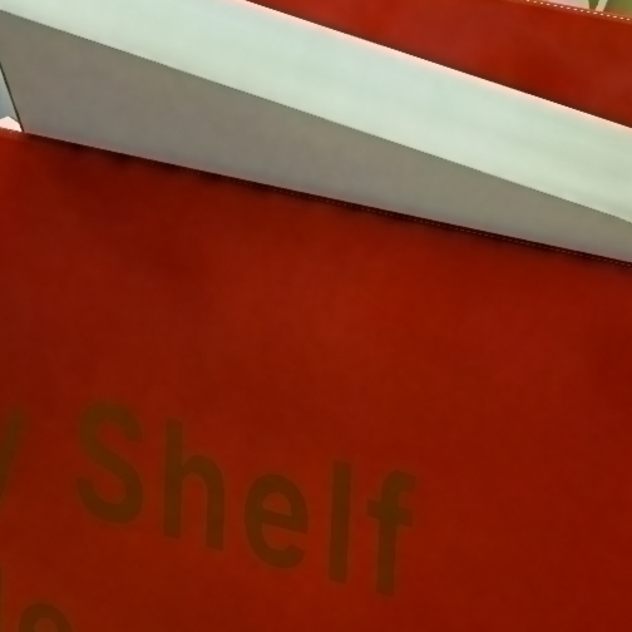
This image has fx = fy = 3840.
Could you work out the distance between pixel (40, 606) and pixel (178, 352), in centimeters? Round it. Reply in plain English.
Roughly 5 centimeters.
Distance from pixel (458, 47) to pixel (603, 352), in centimeters? Round it. Reply in plain English.
~13 centimeters
Could you work out the distance between pixel (320, 394) and pixel (78, 47), in centimeters? Round it. Reply in plain English.
Best guess: 6 centimeters.
Need the farther of pixel (179, 454) and pixel (458, 47) from the camera. Reply in plain English.
Probably pixel (458, 47).
From this vantage point, how far off is pixel (78, 47), in centimeters? Round it. Reply in plain English.
Depth: 48 centimeters.
